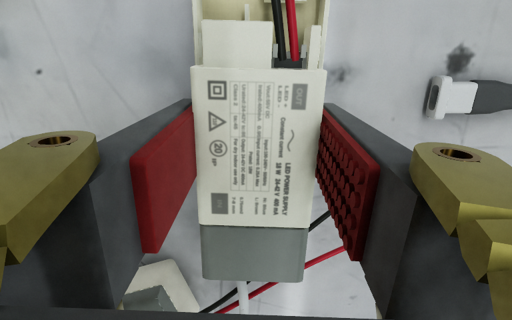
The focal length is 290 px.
alignment offset from the tool axis to the cable connector at (471,97): Right: 87 mm and up: 11 mm
depth of the cable connector at (471,97): 117 mm
